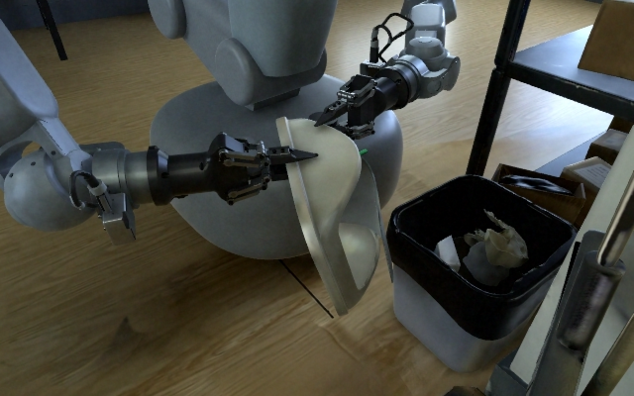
Operator: which is nearer, the spot at 206,65 or the black metal shelf rack at 613,95
Answer in a sentence.
Robot: In the comparison between the spot at 206,65 and the black metal shelf rack at 613,95, the closer to the camera is the black metal shelf rack at 613,95.
Operator: How far away does the crumpled scrap at 489,269 sit from the point where this was shot? Give it in cm. Tell me briefly.
Robot: The crumpled scrap at 489,269 sits 71.2 centimetres from the camera.
Operator: Check whether the spot at 130,246 lies at a greater depth than the spot at 462,386.
Robot: Yes
Operator: I'd like to know the distance between the spot at 206,65 and the spot at 462,386. Give it in cm. Answer in a sentence.
Robot: In the real scene, the spot at 206,65 and the spot at 462,386 are separated by 88.7 centimetres, point to point.
Operator: Find the distance between the spot at 395,120 and the camera. Give it in cm. Answer in a sentence.
Robot: The camera is separated from the spot at 395,120 by 100.5 centimetres.
Operator: Tell me how far it is between the crumpled scrap at 489,269 and the black metal shelf rack at 613,95. Give it in cm. Answer in a sentence.
Robot: From the crumpled scrap at 489,269 to the black metal shelf rack at 613,95 it is 31.5 centimetres.
Operator: Would you say the spot at 421,223 lies more than 100 centimetres from where the camera is?
Robot: No
Operator: What's the distance to the spot at 0,247 from the camera position? Give it in cm. Answer in a sentence.
Robot: The z-distance from the camera to the spot at 0,247 is 101.9 centimetres.
